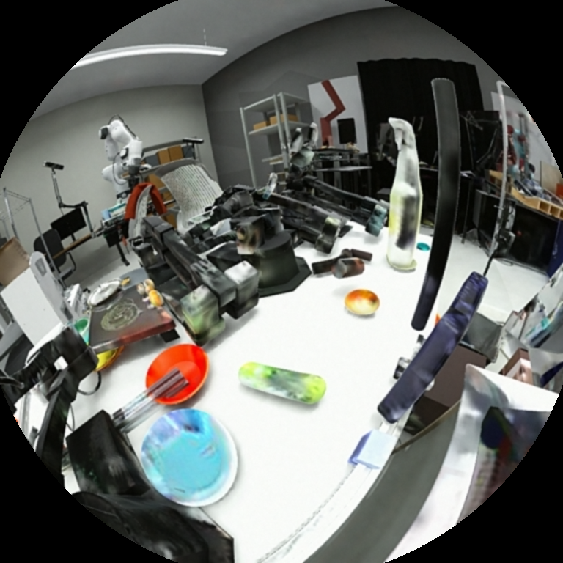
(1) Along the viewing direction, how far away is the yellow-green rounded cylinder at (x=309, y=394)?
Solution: The yellow-green rounded cylinder at (x=309, y=394) sits 165 mm from the camera.
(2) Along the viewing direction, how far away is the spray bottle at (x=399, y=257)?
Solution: The spray bottle at (x=399, y=257) sits 354 mm from the camera.
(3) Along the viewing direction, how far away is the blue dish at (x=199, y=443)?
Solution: The blue dish at (x=199, y=443) sits 150 mm from the camera.
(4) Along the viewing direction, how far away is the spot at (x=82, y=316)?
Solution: The spot at (x=82, y=316) sits 968 mm from the camera.
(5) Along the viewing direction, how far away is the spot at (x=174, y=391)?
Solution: The spot at (x=174, y=391) sits 199 mm from the camera.
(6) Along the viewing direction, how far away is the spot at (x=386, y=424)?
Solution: The spot at (x=386, y=424) sits 132 mm from the camera.
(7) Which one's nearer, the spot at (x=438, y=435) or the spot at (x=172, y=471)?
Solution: Out of the spot at (x=438, y=435) and the spot at (x=172, y=471), closest to the camera is the spot at (x=172, y=471).
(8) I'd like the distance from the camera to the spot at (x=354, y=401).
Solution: From where the picture was taken, the spot at (x=354, y=401) is about 177 mm away.
